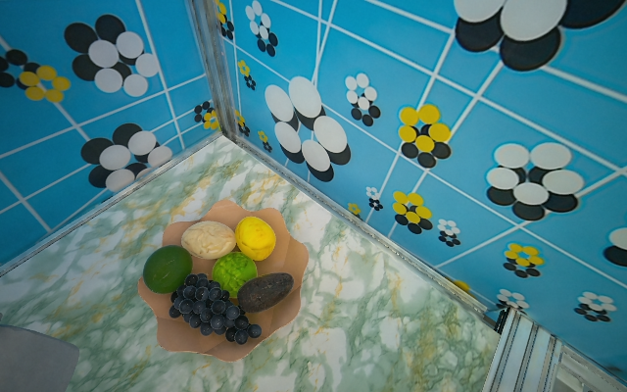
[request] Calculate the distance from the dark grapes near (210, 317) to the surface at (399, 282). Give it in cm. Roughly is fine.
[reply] 32
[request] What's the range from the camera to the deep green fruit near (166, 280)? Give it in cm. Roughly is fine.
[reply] 39
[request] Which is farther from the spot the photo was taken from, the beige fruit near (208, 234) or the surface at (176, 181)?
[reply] surface at (176, 181)
